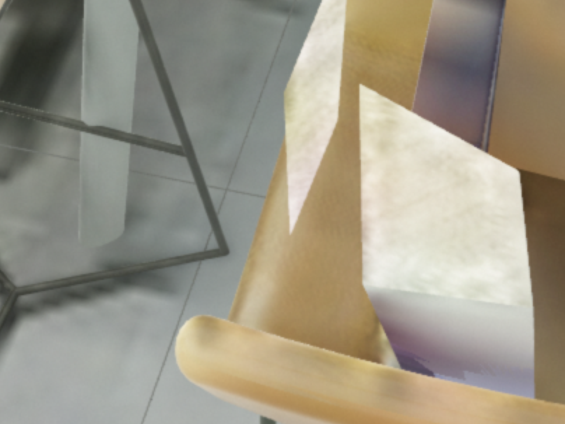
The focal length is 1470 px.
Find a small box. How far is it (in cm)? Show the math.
Location: (449, 191)
Edges: (362, 242), (525, 239)
Span in the image = sqrt((525 - 362)^2 + (242 - 239)^2) = 163 px
Real span: about 8.8 cm
Depth = focal length * real span / span in the image = 1470 * 8.8 / 163 = 79.4 cm
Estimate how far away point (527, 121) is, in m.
1.063
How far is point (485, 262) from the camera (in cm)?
78.6
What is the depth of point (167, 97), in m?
1.672
